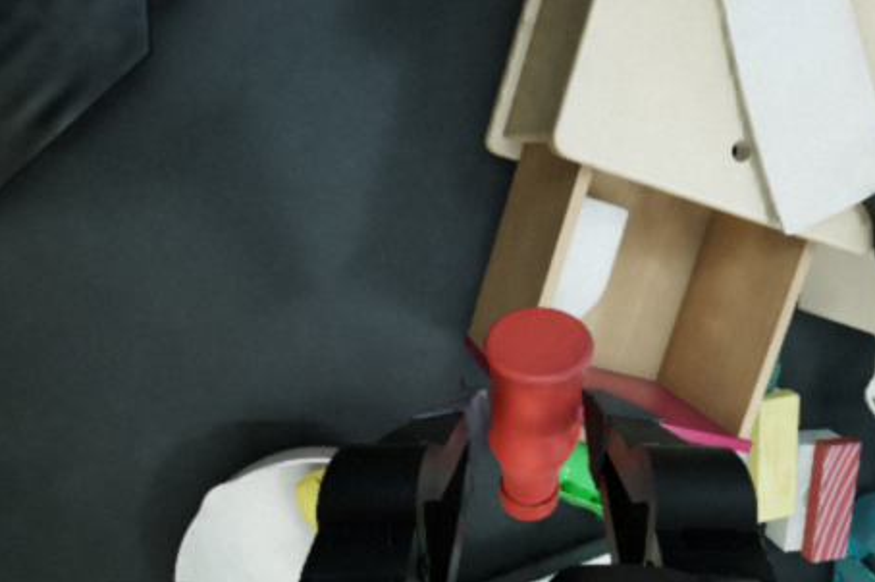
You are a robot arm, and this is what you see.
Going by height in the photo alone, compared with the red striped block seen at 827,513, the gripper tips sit higher.
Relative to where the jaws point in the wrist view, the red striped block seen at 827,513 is 159 millimetres down.
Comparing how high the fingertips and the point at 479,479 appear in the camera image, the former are higher.
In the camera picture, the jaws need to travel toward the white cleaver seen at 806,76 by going up.
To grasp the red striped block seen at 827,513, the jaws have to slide right.
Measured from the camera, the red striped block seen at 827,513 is 423 millimetres away.
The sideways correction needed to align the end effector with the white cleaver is 102 millimetres to the right.
